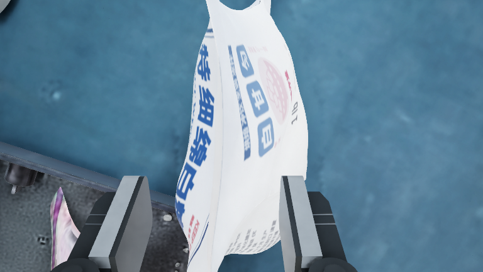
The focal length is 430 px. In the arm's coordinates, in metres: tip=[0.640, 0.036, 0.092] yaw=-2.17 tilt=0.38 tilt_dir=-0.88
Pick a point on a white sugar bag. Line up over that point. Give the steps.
White sugar bag: pixel (267, 143)
Where the gripper would land: (213, 203)
Gap right in the picture ≈ 0.022 m
Gap up in the picture ≈ 0.015 m
Picture right, in the arm's axes = (cos(yaw), sin(yaw)) = (cos(-2.17), sin(-2.17)) = (-0.564, -0.826)
Picture up, in the arm's axes = (-sin(yaw), cos(yaw)) = (0.826, -0.564)
Move = gap right × picture right + gap up × picture up = 0.022 × (-0.564, -0.826) + 0.015 × (0.826, -0.564) = (0.000, -0.027) m
Goal = tip + move = (0.640, 0.036) + (0.000, -0.027) = (0.640, 0.009) m
Distance to move = √(0.000² + (-0.027)²) = 0.027 m
Lined up before moving (within 0.02 m)? 0.027 ≥ 0.02, so no
